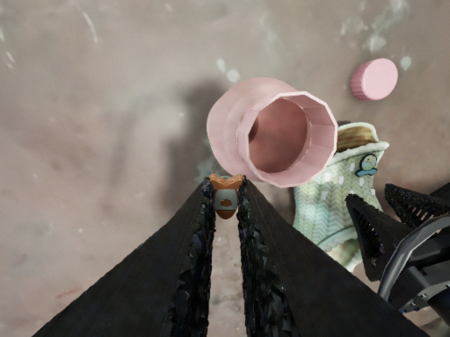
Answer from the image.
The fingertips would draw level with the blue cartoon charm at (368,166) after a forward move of 14.1 centimeters.
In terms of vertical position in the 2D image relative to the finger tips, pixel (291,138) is further up.
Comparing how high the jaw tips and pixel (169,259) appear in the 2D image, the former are higher.
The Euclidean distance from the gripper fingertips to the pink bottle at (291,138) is 11.9 centimeters.
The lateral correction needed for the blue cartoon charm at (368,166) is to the right.
